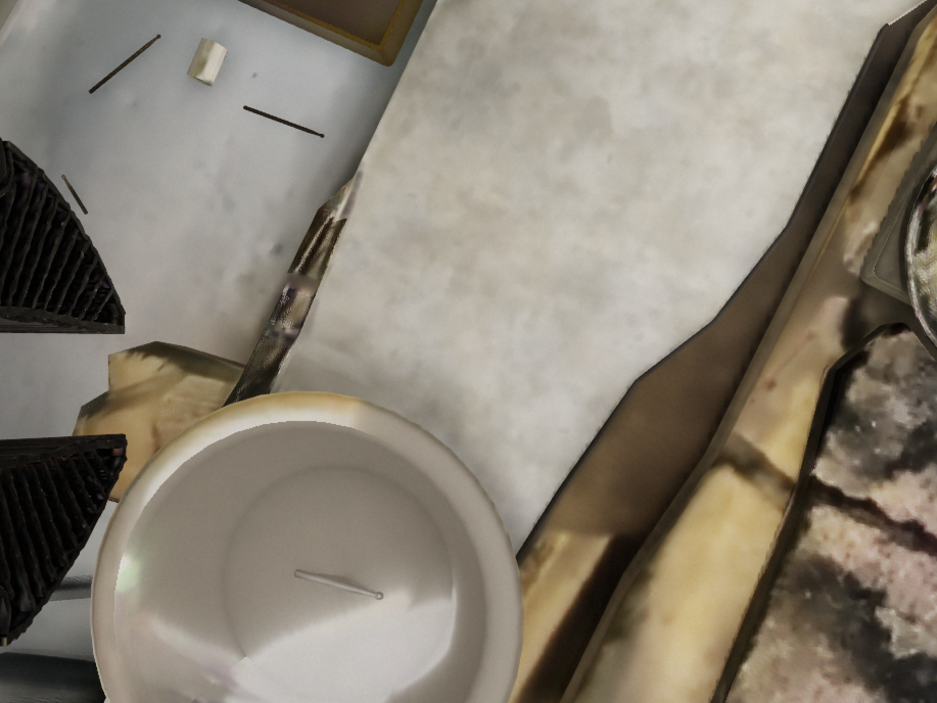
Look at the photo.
Q1. my fingertips and the surface at column 202, row 609, less than 1 in apart?
A1. no

Q2. Move the end effector until it points at the surface at column 406, row 626 — how far in each direction, sideways and vertical?
A2. In the wrist camera view, aligning the jaws with the surface at column 406, row 626 takes a move of 2.1 in to the right and 2.2 in down.

Q3. What about the surface at column 665, row 383, within 8 in of the jaw tips?
A3. yes

Q4. depth from camera for the surface at column 406, row 626
A4. Along the camera's viewing axis, the surface at column 406, row 626 is 9.6 in out.

